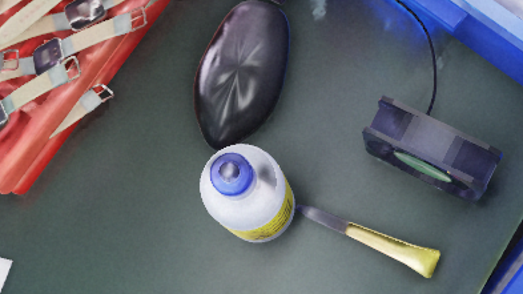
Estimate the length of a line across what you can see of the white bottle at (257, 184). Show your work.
Actual size ≈ 7.6 cm
Opposite edges: (219, 222), (278, 164)
Size in the image = √((278 - 219)² + (222 - 164)²) = 83 px
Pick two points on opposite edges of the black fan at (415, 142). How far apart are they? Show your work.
Actual size ≈ 12.0 cm
Opposite edges: (372, 121), (489, 179)
Size in the image = √((489 - 372)² + (179 - 121)²) = 131 px
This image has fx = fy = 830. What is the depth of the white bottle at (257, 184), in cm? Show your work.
Distance from the camera = focal length × actual size / size in the image = 830 × 7.6 / 83 = 76.0 cm
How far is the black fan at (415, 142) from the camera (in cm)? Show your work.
Distance from the camera = focal length × actual size / size in the image = 830 × 12.0 / 131 = 76.0 cm
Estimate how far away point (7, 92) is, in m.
0.879
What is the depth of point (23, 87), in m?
0.857
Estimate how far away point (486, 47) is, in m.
0.846
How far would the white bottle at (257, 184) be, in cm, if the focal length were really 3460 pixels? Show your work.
Distance from the camera = focal length × actual size / size in the image = 3460 × 7.6 / 83 = 316.8 cm
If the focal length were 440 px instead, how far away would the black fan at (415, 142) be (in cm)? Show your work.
Distance from the camera = focal length × actual size / size in the image = 440 × 12.0 / 131 = 40.3 cm
